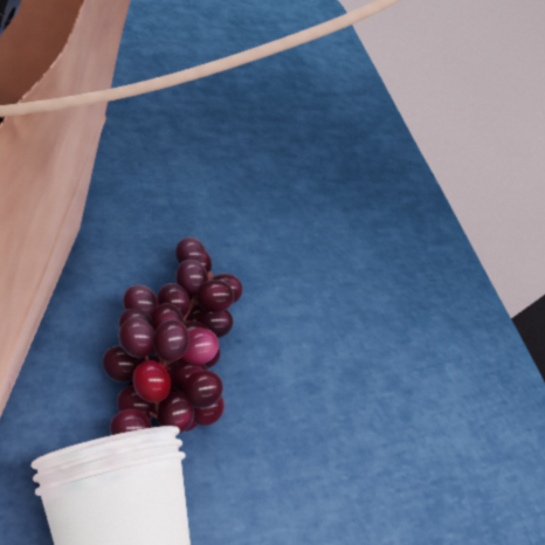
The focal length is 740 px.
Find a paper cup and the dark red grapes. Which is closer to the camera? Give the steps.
Paper cup: pixel (81, 448), depth ~ 34.4 cm
Dark red grapes: pixel (170, 325), depth ~ 41.5 cm
Compare the depths: 34.4 < 41.5
Answer: paper cup
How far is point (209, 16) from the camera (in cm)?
67.8
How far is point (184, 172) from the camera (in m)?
0.56
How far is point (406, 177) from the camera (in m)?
0.62
